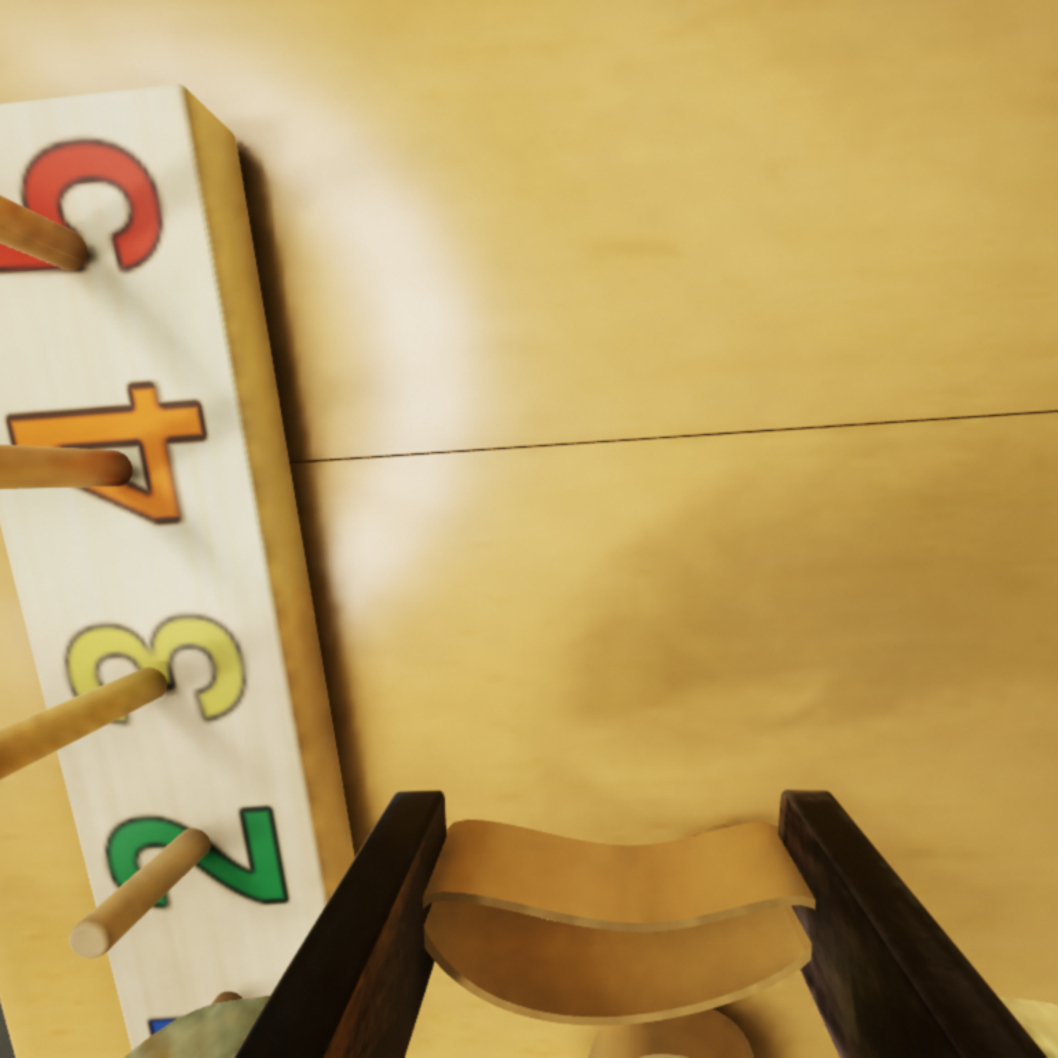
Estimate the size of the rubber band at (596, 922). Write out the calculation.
Actual span ≈ 5.2 cm
Edge pixels: (425, 921), (801, 924)
Span in the image = √((801 - 425)² + (924 - 921)²) = 376 px
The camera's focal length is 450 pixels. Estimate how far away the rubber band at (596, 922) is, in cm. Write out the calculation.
Depth = focal length · actual span / span in the image = 450 · 5.2 / 376 = 6.2 cm
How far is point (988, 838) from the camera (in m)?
0.111
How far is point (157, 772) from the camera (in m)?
0.096
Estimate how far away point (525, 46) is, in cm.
9.0
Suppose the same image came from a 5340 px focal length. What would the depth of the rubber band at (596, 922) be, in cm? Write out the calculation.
Depth = focal length · actual span / span in the image = 5340 · 5.2 / 376 = 73.9 cm
